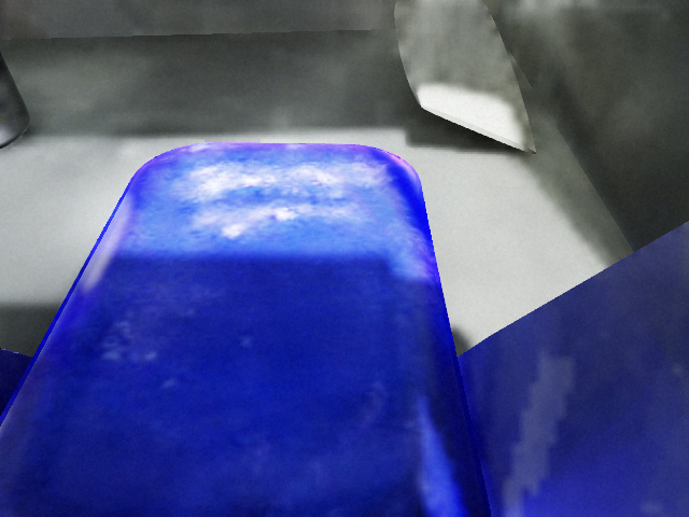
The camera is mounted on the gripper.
the tube at (450, 66) depth from viewpoint ... 16.1 cm
camera range to point (615, 162) ... 13.9 cm
depth of point (32, 87) ... 19.8 cm
estimated depth of point (393, 112) ... 18.2 cm
distance from the tube at (450, 66) to point (615, 162) ... 5.5 cm
straight-line distance point (43, 196) to point (560, 12) ... 16.6 cm
depth of point (562, 321) ... 4.4 cm
nearer of point (560, 12) and point (101, 407) ... point (101, 407)
